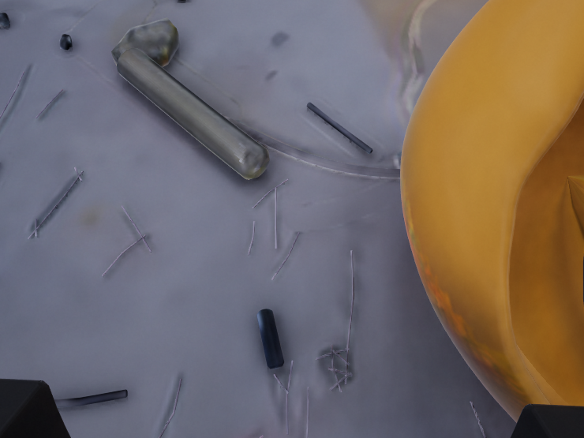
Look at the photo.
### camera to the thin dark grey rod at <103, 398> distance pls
8.1 in

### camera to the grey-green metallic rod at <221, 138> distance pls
10.1 in

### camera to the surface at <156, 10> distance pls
13.1 in

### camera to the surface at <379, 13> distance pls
13.3 in

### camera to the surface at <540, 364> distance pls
7.0 in

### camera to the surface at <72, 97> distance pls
11.5 in

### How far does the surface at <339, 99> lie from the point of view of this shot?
11.7 in

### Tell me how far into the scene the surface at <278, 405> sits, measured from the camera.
8.3 in

